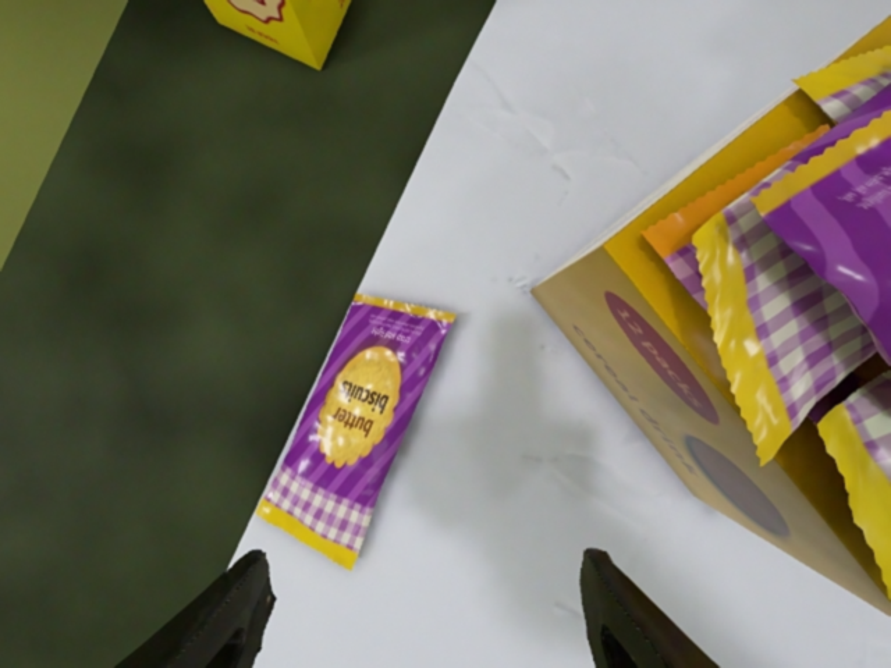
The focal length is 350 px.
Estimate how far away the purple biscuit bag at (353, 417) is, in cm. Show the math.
True size ≈ 18.3 cm
Edge pixels: (303, 542), (401, 302)
Size in pixels = √((401 − 303)² + (542 − 302)²) = 259 px
Depth = focal length × true size / size in pixels = 350 × 18.3 / 259 = 24.7 cm
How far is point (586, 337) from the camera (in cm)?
22.8
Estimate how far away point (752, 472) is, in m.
0.162
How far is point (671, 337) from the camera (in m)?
0.144
